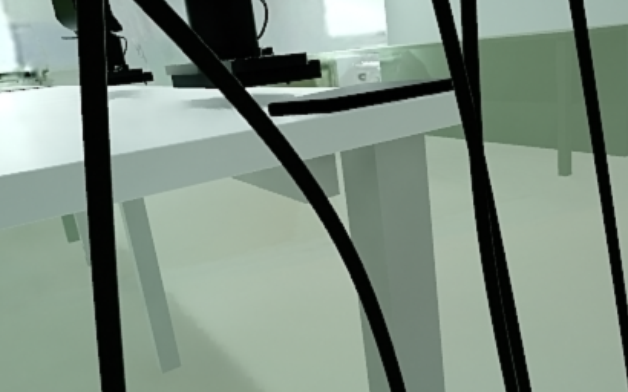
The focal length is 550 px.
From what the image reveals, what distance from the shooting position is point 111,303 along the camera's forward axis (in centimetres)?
10.8

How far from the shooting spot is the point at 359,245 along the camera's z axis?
0.466 m

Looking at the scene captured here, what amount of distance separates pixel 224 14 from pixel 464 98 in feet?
1.336

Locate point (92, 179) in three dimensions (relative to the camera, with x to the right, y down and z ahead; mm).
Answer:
(-39, -3, 104)

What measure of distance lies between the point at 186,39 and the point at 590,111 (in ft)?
0.447

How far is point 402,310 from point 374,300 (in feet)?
1.062

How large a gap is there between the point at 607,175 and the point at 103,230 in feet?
0.535

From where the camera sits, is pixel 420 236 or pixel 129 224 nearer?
pixel 420 236

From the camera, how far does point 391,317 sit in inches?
17.66

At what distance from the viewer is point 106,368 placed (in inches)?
4.34

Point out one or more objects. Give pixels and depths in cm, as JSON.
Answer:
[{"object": "flat black slab", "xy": [333, 101], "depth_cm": 35.9}]

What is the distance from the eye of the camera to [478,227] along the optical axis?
0.519 feet

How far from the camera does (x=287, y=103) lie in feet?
1.214

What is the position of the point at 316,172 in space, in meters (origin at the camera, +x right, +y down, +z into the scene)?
(0.003, -0.018, 0.419)

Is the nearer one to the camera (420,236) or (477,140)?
(477,140)

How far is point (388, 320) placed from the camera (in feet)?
1.490

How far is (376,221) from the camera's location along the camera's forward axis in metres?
0.434

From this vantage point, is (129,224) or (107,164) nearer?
(107,164)
